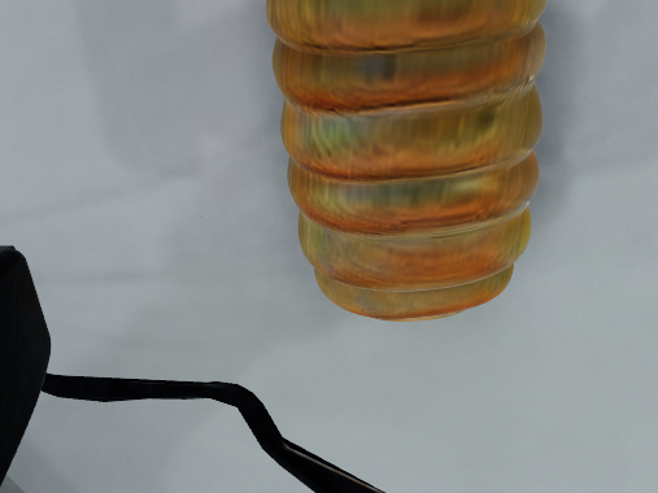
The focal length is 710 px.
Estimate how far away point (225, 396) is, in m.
0.179
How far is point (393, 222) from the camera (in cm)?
17.8
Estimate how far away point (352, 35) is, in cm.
14.8
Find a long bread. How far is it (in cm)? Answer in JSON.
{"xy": [431, 116], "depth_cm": 16.2}
